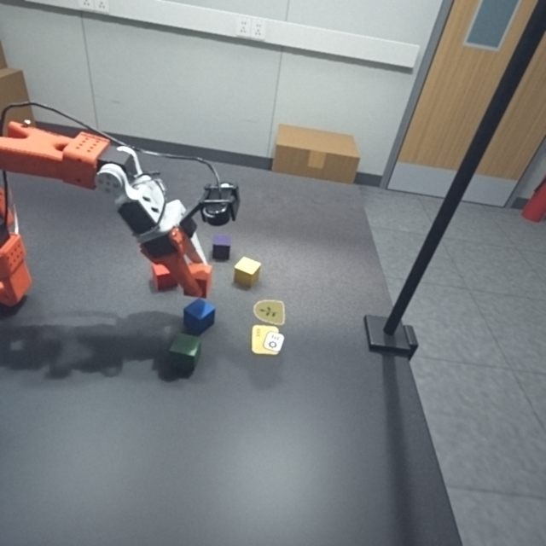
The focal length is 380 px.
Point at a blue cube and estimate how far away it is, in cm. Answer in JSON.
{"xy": [199, 309], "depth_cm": 48.5}
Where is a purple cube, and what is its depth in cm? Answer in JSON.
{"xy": [224, 243], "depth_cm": 60.8}
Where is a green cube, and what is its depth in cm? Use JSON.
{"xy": [181, 348], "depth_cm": 43.2}
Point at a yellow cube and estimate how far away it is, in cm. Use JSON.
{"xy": [244, 273], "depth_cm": 56.3}
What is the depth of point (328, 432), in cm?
41.0
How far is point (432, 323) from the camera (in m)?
1.685
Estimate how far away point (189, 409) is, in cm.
40.7
